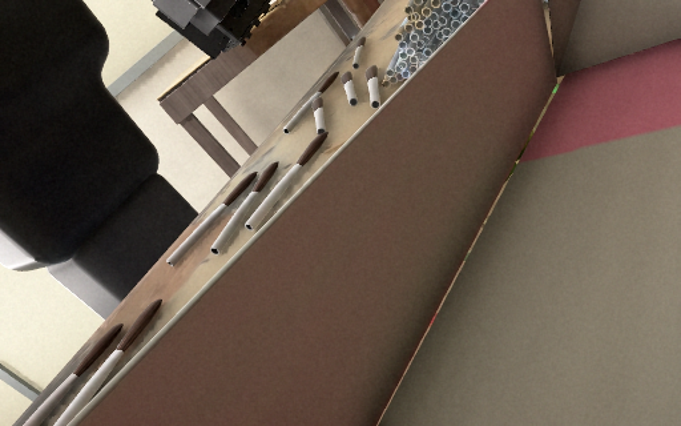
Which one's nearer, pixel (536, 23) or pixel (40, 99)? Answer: pixel (536, 23)
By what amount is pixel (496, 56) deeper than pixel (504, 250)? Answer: 2.1 cm
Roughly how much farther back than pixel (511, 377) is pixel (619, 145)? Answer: 3.1 cm
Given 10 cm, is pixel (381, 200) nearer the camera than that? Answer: yes
